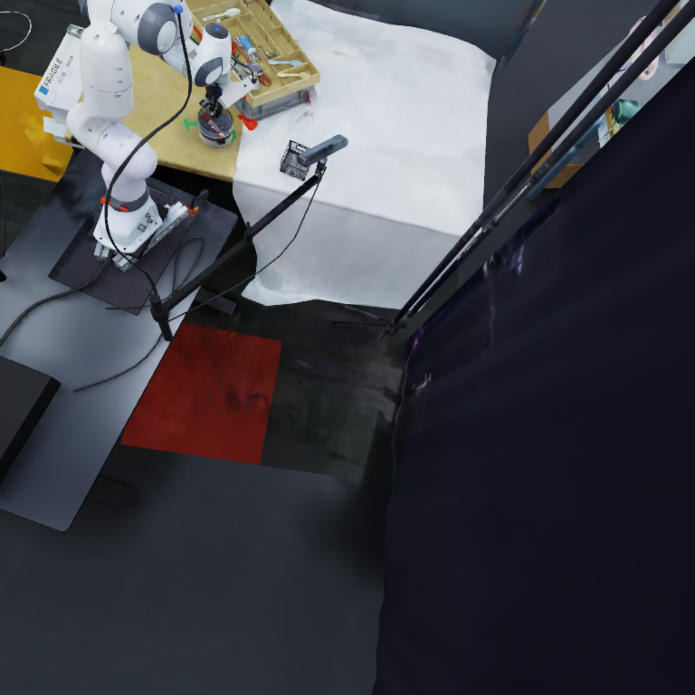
**Question:** Please identify which of the spot at pixel x=73, y=259 and the wooden cutlery tray near x=254, y=33 is nearest the camera.
**Answer:** The spot at pixel x=73, y=259 sits closer.

**Question:** Less than 20 ft from the camera: is that where the black mesh basket near x=289, y=171 is? Answer yes or no.
**Answer:** yes

**Question:** Between the spot at pixel x=58, y=338 and the spot at pixel x=328, y=566, what's closest to the camera?
**Answer:** The spot at pixel x=58, y=338, I think.

